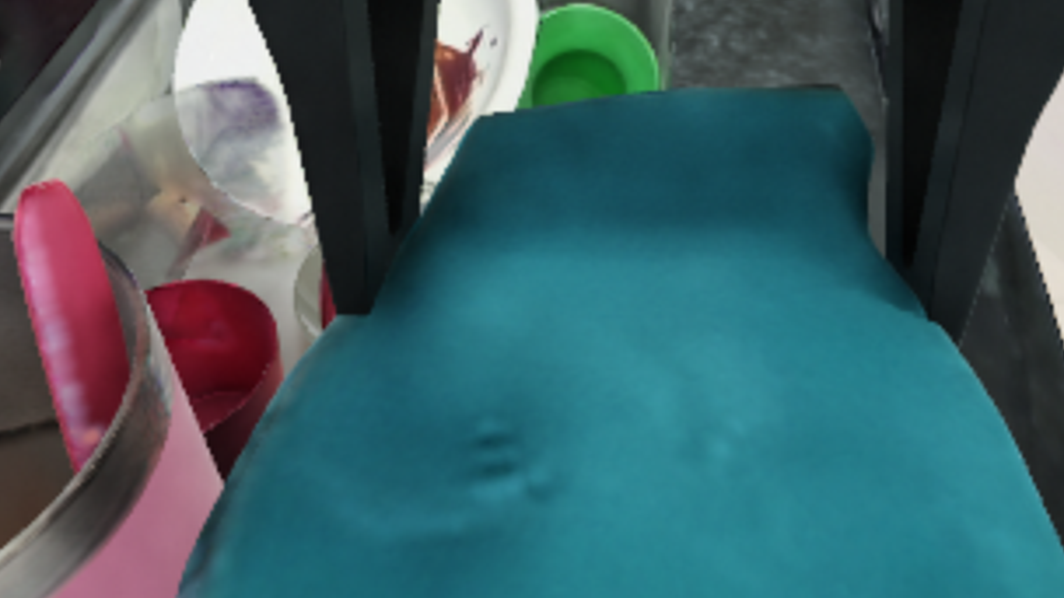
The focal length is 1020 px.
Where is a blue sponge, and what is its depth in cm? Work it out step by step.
Position in the image: (817, 519)
Endpoints: (192, 545), (1032, 477)
Apparent span = √((1032 - 192)² + (545 - 477)²) = 843 px
Real span ≈ 7.8 cm
Depth = focal length · real span / apparent span = 1020 · 7.8 / 843 = 9.4 cm
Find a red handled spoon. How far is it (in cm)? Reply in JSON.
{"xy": [89, 386], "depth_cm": 19.8}
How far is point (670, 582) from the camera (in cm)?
8.8
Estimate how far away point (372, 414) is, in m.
0.106
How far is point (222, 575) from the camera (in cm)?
9.0
